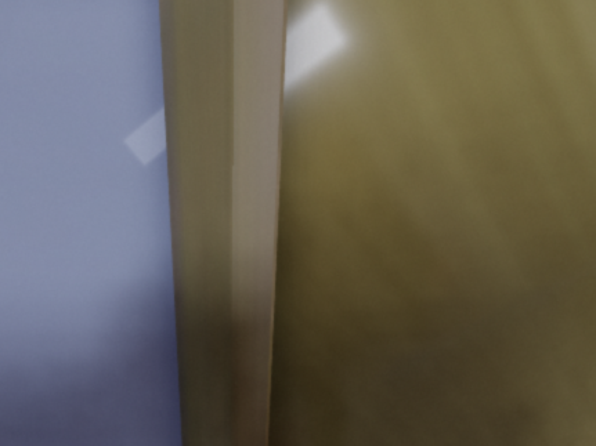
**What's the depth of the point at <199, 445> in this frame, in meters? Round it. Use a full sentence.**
In this image, the depth of the point at <199, 445> is roughly 0.11 m.

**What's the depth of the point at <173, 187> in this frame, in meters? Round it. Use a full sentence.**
In this image, the depth of the point at <173, 187> is roughly 0.10 m.

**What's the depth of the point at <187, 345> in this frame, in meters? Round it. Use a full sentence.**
In this image, the depth of the point at <187, 345> is roughly 0.11 m.

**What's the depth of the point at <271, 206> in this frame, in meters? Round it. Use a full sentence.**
In this image, the depth of the point at <271, 206> is roughly 0.09 m.

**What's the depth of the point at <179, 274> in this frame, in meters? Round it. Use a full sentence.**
In this image, the depth of the point at <179, 274> is roughly 0.10 m.

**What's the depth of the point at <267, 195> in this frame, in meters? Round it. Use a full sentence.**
In this image, the depth of the point at <267, 195> is roughly 0.09 m.

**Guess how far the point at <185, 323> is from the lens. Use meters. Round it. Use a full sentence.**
The camera sees the point at <185, 323> at a depth of 0.11 m.

